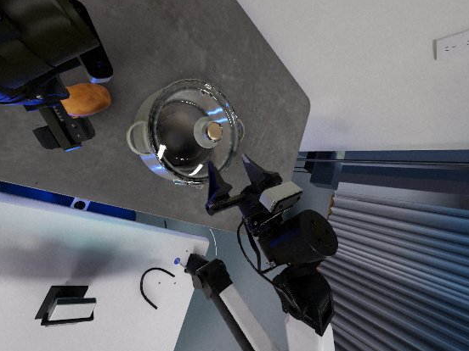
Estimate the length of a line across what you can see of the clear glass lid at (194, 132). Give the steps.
Actual size ~ 23.2 cm
Opposite edges: (194, 78), (194, 183)
Size in the image = 183 - 78 = 105 px
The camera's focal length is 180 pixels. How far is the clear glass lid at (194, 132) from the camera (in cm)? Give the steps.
Depth = focal length * actual size / size in the image = 180 * 23.2 / 105 = 39.8 cm
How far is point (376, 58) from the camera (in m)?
0.677
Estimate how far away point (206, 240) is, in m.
0.611
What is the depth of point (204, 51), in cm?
57.0
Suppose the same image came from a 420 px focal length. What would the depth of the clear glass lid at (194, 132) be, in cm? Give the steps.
Depth = focal length * actual size / size in the image = 420 * 23.2 / 105 = 92.8 cm
